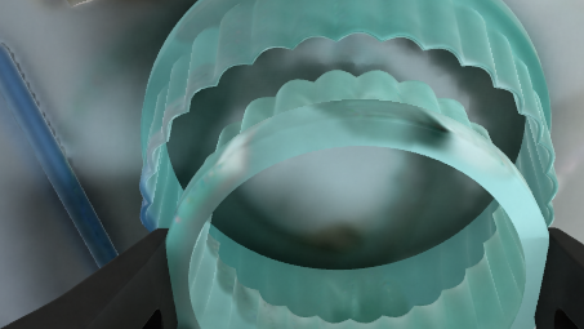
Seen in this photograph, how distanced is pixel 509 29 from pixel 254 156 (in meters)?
0.065

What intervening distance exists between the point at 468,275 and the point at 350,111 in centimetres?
5.8

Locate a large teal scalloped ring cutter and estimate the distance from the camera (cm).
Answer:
[268,19], 13.0 cm

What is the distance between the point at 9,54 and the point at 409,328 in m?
0.103

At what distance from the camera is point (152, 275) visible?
0.372 ft

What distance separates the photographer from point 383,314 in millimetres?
172

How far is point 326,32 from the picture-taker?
0.122 m

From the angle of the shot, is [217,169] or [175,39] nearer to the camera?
[217,169]

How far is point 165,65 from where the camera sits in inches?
5.99

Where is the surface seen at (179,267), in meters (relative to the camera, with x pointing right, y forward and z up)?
(-0.019, 0.124, -0.017)

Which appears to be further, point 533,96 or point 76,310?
point 533,96

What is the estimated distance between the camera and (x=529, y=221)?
0.116m

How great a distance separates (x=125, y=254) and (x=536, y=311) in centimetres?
7.1

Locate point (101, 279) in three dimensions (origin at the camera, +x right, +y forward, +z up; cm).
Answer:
(-2.6, 10.2, -1.6)

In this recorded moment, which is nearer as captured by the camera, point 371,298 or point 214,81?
point 214,81

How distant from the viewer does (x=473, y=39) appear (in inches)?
5.11

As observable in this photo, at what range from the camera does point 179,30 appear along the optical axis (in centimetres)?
14.9

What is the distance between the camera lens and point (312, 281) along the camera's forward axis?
0.186m
